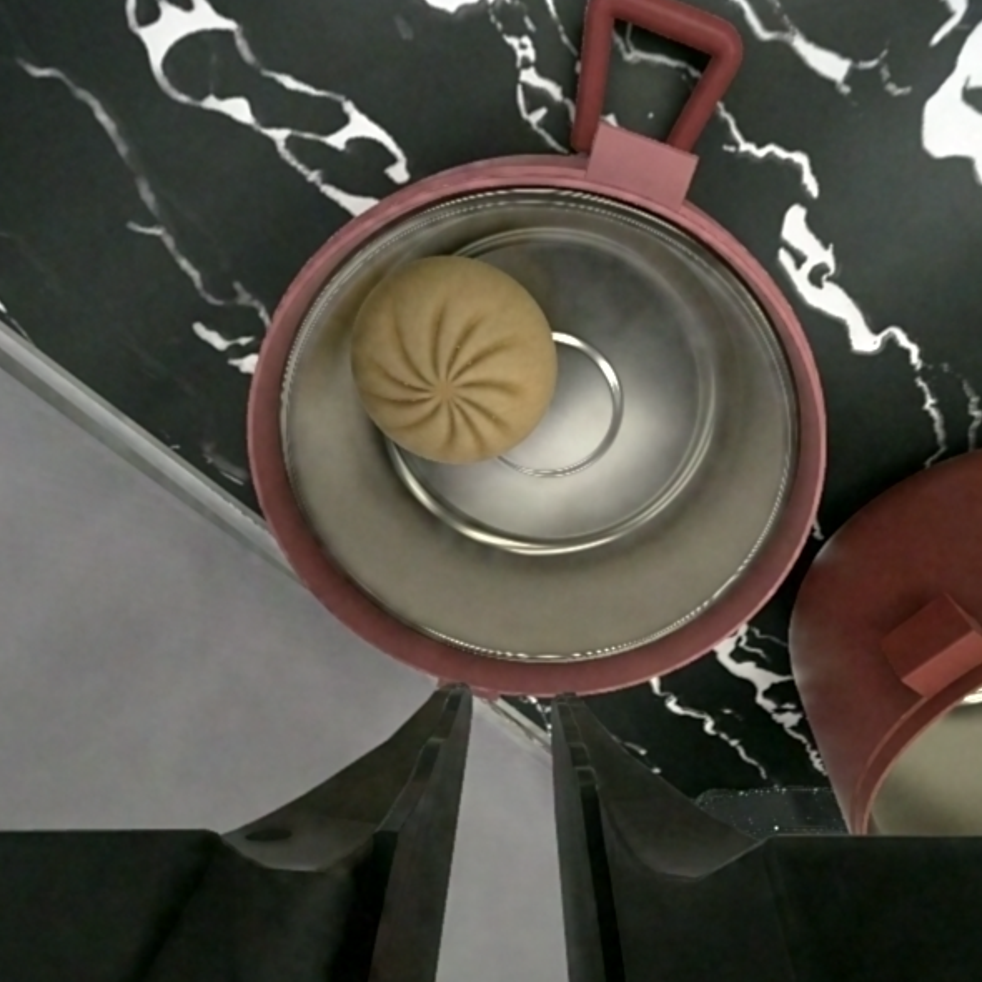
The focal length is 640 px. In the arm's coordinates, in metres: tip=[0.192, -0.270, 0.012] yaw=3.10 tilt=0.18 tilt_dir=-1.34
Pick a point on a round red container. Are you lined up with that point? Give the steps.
Round red container: at (541, 585)
Where the gripper would land: (535, 465)
Error right in the image ≈ 0.005 m
Error up in the image ≈ -0.041 m
Image right, in the arm's axes = (cos(yaw), sin(yaw)) = (cos(3.10), sin(3.10)) = (-0.999, 0.042)
Image up, in the arm's axes = (-sin(yaw), cos(yaw)) = (-0.042, -0.999)
Move = error right * image right + error up * image up = 0.005 * (-0.999, 0.042) + (-0.041) * (-0.042, -0.999) = (-0.003, 0.041) m
Goal = tip + move = (0.192, -0.270) + (-0.003, 0.041) = (0.189, -0.229) m
Distance to move = sqrt((-0.003)^2 + 0.041^2) = 0.041 m
Lined up (within 0.02 m)? 0.041 >= 0.02, so no
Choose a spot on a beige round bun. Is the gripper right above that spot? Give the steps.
Beige round bun: at (473, 328)
Where the gripper would land: (535, 465)
Error right in the image ≈ -0.016 m
Error up in the image ≈ 0.054 m
Image right, in the arm's axes = (cos(yaw), sin(yaw)) = (cos(3.10), sin(3.10)) = (-0.999, 0.042)
Image up, in the arm's axes = (-sin(yaw), cos(yaw)) = (-0.042, -0.999)
Move = error right * image right + error up * image up = -0.016 * (-0.999, 0.042) + 0.054 * (-0.042, -0.999) = (0.014, -0.055) m
Goal = tip + move = (0.192, -0.270) + (0.014, -0.055) = (0.206, -0.325) m
Distance to move = sqrt(0.014^2 + (-0.055)^2) = 0.057 m
Lined up (within 0.02 m)? 0.057 >= 0.02, so no
